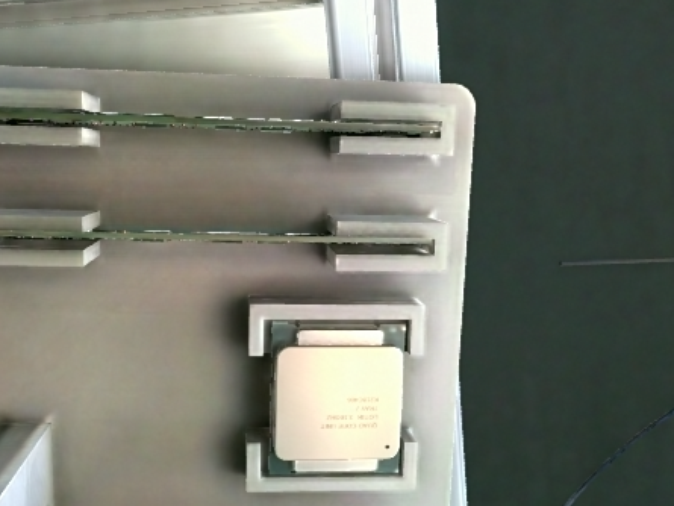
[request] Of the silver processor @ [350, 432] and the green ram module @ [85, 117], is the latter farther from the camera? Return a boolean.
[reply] False
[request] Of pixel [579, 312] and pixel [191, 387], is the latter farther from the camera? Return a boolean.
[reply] False
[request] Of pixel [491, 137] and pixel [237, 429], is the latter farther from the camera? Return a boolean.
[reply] False
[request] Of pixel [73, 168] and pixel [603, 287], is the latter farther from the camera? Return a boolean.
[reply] True
